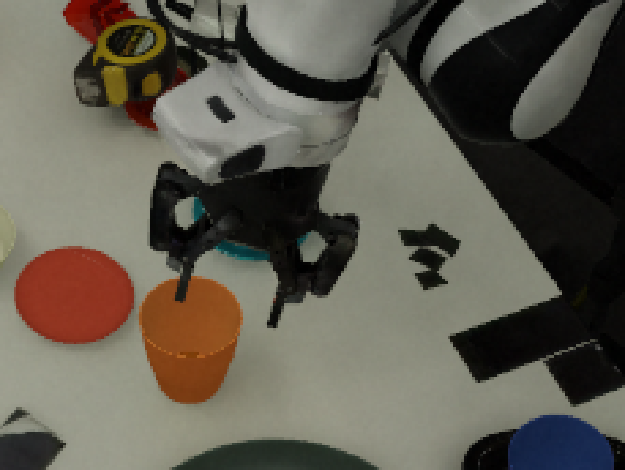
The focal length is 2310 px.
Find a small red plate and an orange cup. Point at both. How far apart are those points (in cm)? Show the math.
Small red plate: pixel (64, 285), depth ≈ 184.6 cm
Orange cup: pixel (197, 351), depth ≈ 181.9 cm
Gap in the image plane ≈ 12.1 cm
Depth gap = 184.6 - 181.9 = 2.7 cm
Straight-line distance = sqrt(gap in the image plane^2 + depth gap^2) = sqrt(12.1^2 + 2.7^2) = 12.4 cm
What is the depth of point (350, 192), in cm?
192.1
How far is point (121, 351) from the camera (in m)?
1.821
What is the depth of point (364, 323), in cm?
184.9
